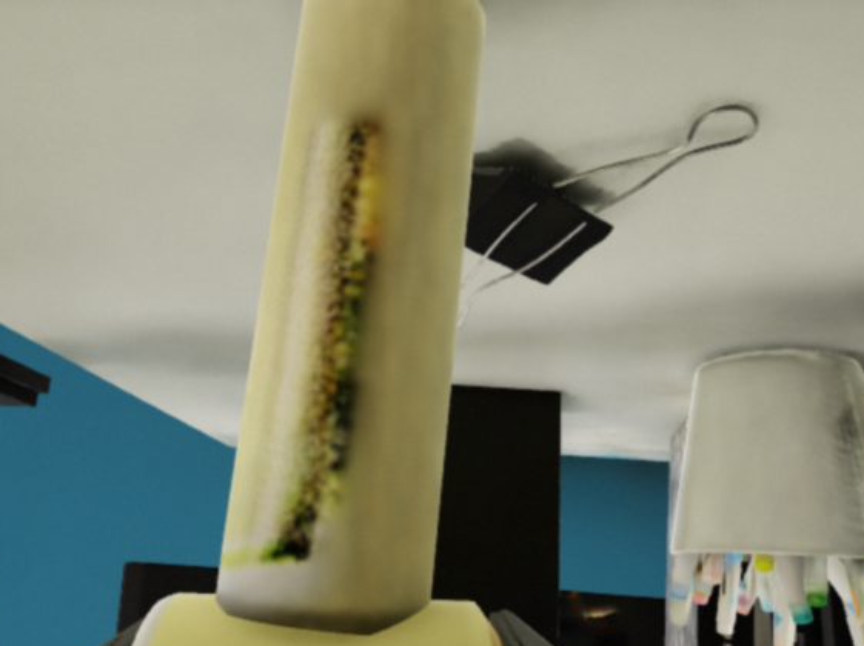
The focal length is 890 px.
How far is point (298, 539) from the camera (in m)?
0.118
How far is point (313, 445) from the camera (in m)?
0.121
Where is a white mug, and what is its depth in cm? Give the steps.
Location: (826, 463)
Edge pixels: (793, 555), (798, 350)
Span in the image = √((798 − 793)² + (555 − 350)²) = 205 px
Physical span ≈ 9.8 cm
Depth = focal length × physical span ÷ span in the image = 890 × 9.8 ÷ 205 = 42.5 cm
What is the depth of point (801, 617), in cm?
37.9
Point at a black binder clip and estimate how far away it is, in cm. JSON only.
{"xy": [509, 237], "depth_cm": 26.2}
